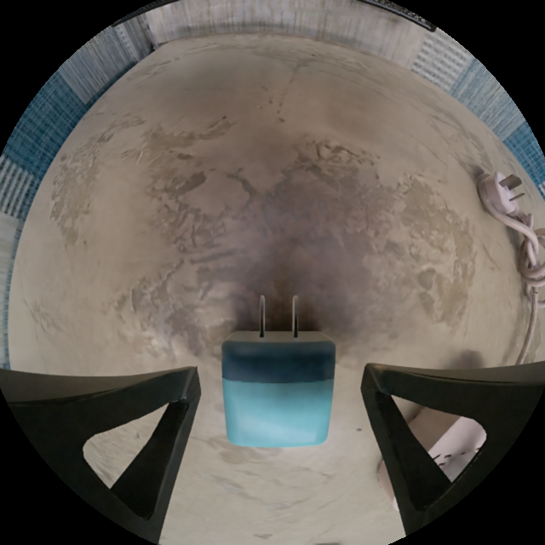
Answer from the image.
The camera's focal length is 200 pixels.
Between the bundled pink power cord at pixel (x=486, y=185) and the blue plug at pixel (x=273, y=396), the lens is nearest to the blue plug.
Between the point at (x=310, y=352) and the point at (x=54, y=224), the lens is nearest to the point at (x=310, y=352).
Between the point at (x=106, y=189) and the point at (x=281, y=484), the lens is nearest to the point at (x=281, y=484).
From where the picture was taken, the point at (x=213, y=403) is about eighty-five millimetres away.
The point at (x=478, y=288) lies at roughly eighty-nine millimetres from the camera.
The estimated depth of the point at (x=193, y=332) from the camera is eighty-nine millimetres.
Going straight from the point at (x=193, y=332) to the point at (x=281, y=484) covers one hundred twelve millimetres.
